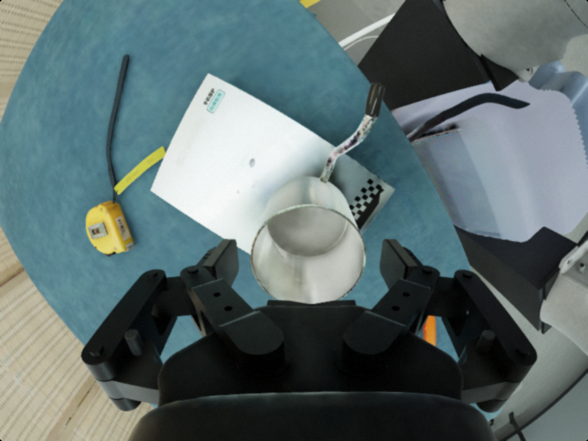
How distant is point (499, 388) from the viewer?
45mm

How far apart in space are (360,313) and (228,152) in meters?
0.17

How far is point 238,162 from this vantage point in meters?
0.20

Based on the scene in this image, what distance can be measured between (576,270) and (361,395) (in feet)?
1.78

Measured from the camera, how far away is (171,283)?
100mm

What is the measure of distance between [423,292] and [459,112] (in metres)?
0.36

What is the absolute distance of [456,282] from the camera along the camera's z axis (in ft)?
0.29

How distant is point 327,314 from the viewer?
77 millimetres

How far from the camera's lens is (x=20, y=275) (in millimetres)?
463

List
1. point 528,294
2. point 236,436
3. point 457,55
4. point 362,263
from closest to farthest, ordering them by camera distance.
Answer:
point 236,436 → point 362,263 → point 457,55 → point 528,294

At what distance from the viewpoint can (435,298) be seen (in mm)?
93

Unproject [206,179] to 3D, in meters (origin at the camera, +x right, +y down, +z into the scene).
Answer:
(-0.075, -0.035, 0.205)

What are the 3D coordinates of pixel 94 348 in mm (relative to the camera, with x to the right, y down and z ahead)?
(-58, 37, 50)

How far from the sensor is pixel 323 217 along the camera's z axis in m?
0.21

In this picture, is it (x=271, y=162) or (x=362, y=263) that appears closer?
(x=362, y=263)

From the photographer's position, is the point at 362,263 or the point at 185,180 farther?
the point at 185,180

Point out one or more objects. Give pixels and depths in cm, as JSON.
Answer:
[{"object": "yellow tape measure", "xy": [104, 234], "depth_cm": 24.4}, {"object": "metal container", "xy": [295, 250], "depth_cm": 22.0}]

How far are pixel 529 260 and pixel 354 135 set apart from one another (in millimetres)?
504
